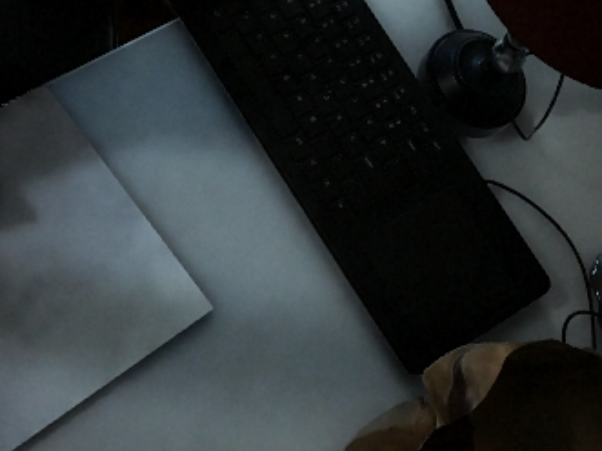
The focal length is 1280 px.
camera depth of the black keyboard at 335,77: 968 mm
depth of the spot at 479,153: 1008 mm
sensor-to-spot at 99,444 distance: 838 mm
camera depth of the spot at 15,437: 817 mm
the spot at 419,64 camera distance: 1020 mm
sensor-to-spot at 164,128 distance: 930 mm
the spot at 15,437 / the black keyboard at 335,77 distance: 353 mm
the spot at 239,331 depth estimate: 894 mm
